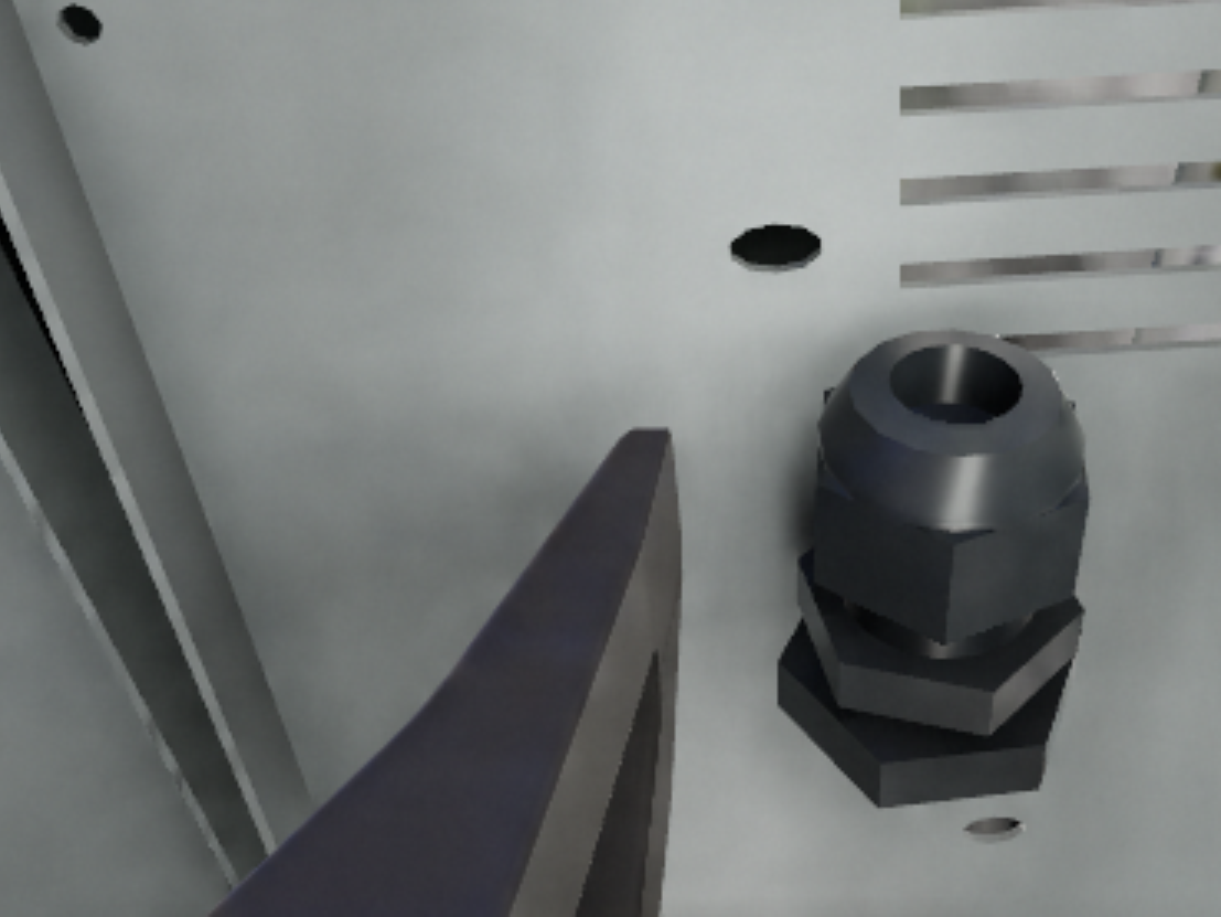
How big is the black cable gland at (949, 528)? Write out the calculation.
Real size: about 3.4 cm
Opposite edges: (904, 803), (982, 335)
Size in pixels = sqrt((982 - 904)^2 + (803 - 335)^2) = 474 px
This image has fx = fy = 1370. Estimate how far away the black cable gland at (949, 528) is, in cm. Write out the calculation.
Depth = focal length * real size / size in pixels = 1370 * 3.4 / 474 = 9.8 cm
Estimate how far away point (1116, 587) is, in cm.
12.0
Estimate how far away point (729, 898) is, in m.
0.142
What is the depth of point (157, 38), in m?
0.088
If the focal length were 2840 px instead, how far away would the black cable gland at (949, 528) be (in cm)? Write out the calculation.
Depth = focal length * real size / size in pixels = 2840 * 3.4 / 474 = 20.4 cm
